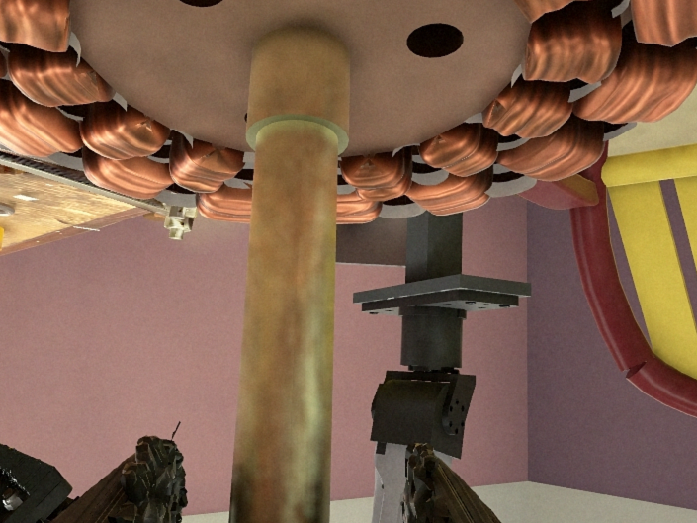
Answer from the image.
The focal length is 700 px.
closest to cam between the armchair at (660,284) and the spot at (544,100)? the spot at (544,100)
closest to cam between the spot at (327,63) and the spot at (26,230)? the spot at (327,63)
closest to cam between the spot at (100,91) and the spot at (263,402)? the spot at (263,402)
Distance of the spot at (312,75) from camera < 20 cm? yep
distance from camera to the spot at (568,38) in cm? 10.5 cm
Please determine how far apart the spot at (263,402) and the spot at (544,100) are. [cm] 7.3 cm
